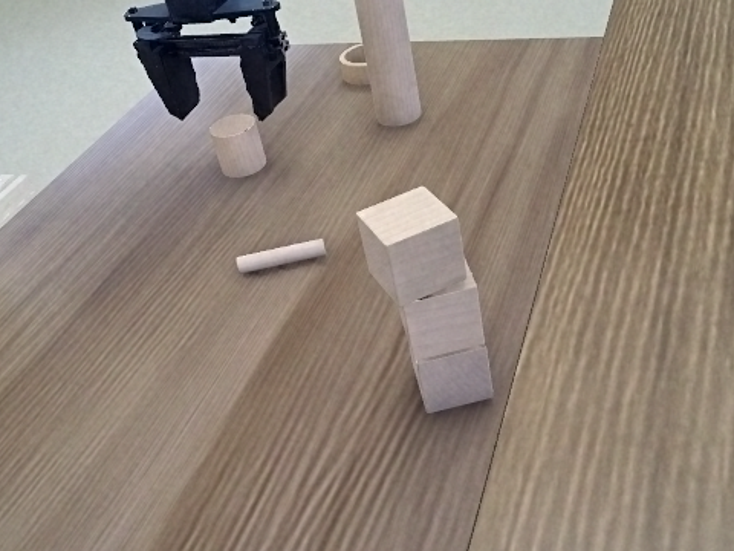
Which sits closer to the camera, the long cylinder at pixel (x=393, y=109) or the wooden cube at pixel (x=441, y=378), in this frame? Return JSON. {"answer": "wooden cube"}
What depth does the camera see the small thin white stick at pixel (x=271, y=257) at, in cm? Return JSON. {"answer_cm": 47}
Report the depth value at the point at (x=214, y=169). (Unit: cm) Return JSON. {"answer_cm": 58}
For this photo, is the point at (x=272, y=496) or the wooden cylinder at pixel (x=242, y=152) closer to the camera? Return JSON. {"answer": "point at (x=272, y=496)"}
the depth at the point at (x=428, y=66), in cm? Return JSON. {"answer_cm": 65}
